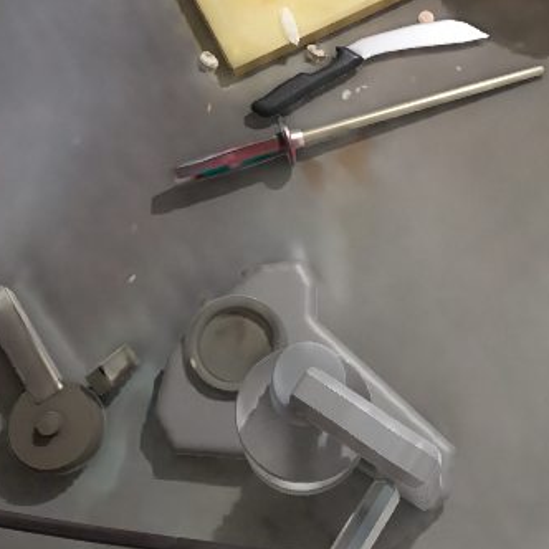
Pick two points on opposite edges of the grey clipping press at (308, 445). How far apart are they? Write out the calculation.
Real size ~ 28.7 cm
Endpoints: (199, 311), (391, 547)
Size in pixels = sqrt((391 - 199)**2 + (547 - 311)**2) = 304 px
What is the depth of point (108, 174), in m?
1.040
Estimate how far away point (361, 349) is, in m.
0.985
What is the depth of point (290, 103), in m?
1.058
